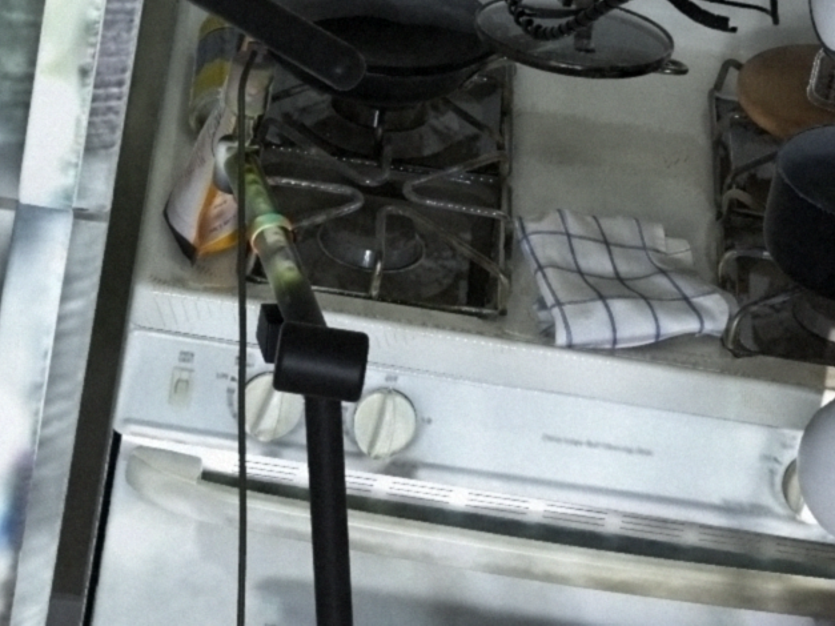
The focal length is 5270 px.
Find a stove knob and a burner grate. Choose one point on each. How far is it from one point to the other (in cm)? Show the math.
Stove knob: pixel (376, 432), depth ≈ 412.6 cm
Burner grate: pixel (312, 152), depth ≈ 429.5 cm
Gap across the image ≈ 22.2 cm
Depth gap = 429.5 - 412.6 = 16.9 cm
Straight-line distance = √(gap across the image² + depth gap²) = √(22.2² + 16.9²) = 27.9 cm
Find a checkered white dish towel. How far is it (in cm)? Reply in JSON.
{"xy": [651, 280], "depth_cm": 421.5}
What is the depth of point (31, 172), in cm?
393.5
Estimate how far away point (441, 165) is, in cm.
441.6
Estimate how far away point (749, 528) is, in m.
4.160
